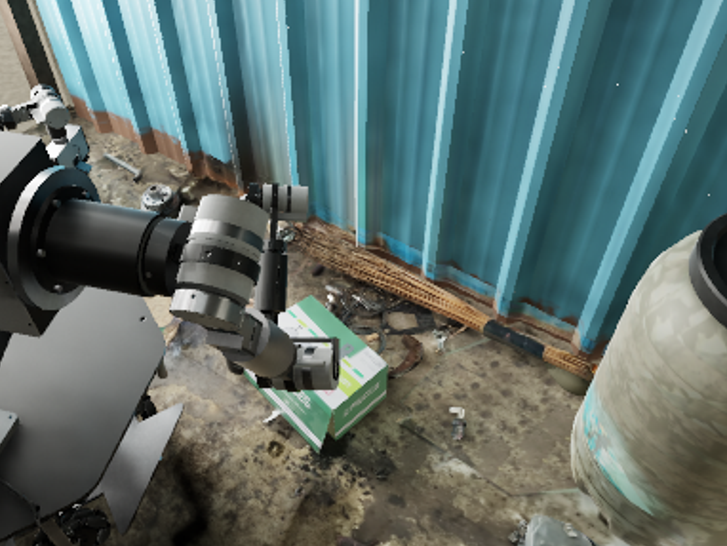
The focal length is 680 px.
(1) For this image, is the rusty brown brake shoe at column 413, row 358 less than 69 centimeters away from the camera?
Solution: no
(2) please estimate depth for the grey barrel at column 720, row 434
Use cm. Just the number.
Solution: 97.5
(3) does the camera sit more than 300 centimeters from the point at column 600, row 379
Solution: no
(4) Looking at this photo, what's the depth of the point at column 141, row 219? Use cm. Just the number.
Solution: 89.9
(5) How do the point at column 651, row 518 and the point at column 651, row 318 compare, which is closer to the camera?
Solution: point at column 651, row 318
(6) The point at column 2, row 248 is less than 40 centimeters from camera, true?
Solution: no
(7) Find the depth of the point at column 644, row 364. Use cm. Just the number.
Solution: 104.4
